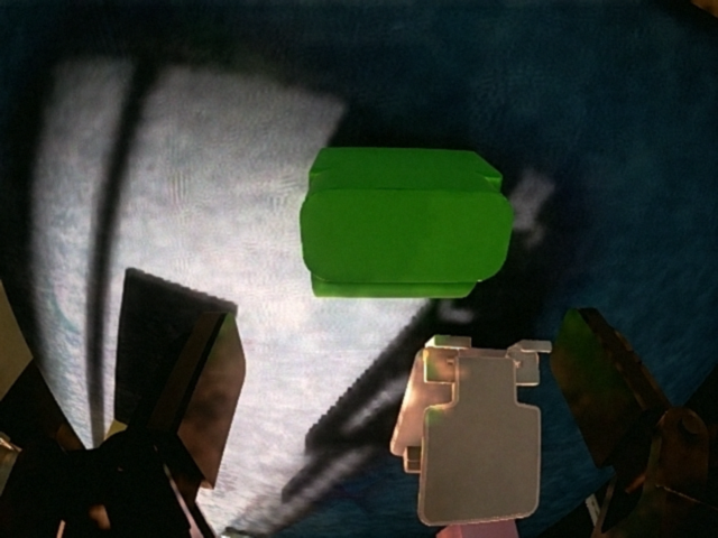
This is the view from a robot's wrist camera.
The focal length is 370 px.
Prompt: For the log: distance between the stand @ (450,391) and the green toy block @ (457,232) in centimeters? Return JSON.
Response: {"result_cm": 14.0}

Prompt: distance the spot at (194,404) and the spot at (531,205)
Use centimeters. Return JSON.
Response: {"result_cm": 15.7}

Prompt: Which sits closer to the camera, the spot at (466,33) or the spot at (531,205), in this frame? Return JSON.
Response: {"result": "spot at (466,33)"}

